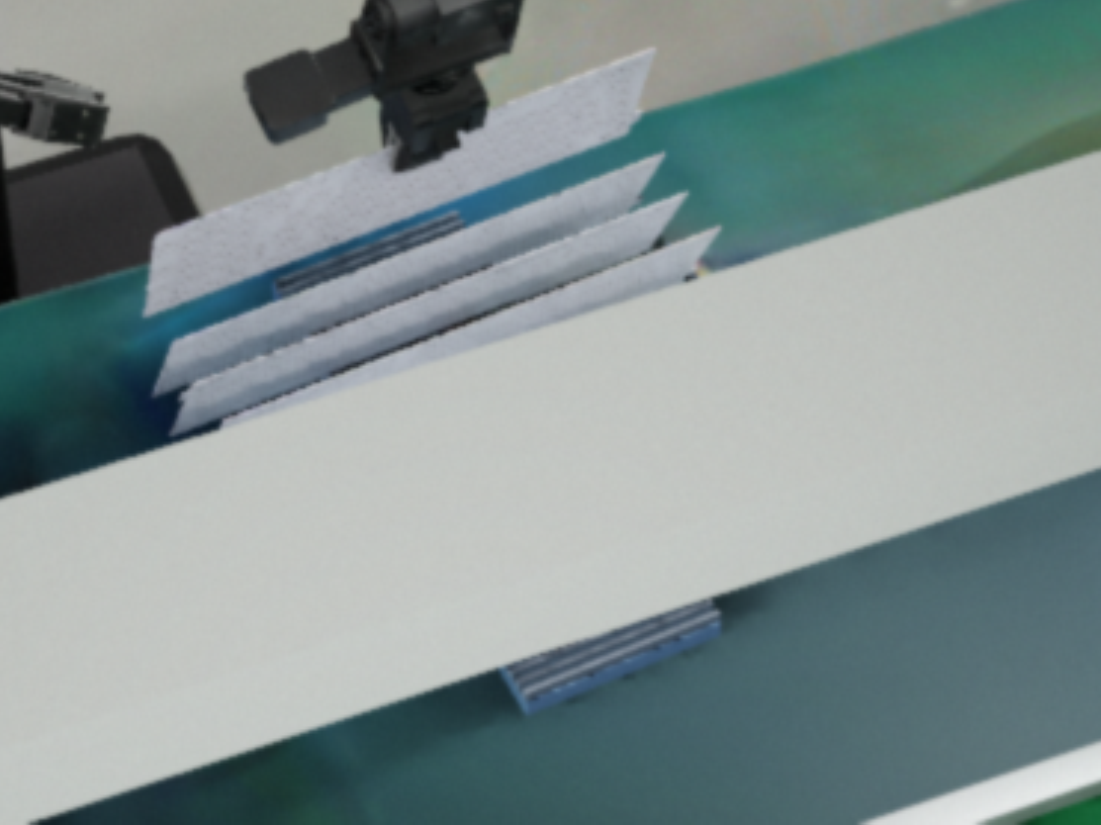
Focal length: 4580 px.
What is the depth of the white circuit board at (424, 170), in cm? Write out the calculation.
Actual span ≈ 37.3 cm
Opposite edges: (148, 276), (643, 88)
Span in pixels = √((643 − 148)² + (276 − 88)²) = 529 px
Depth = focal length × actual span ÷ span in pixels = 4580 × 37.3 ÷ 529 = 322.9 cm
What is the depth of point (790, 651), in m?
3.059
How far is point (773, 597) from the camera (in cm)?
308.6
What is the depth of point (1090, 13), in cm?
340.9
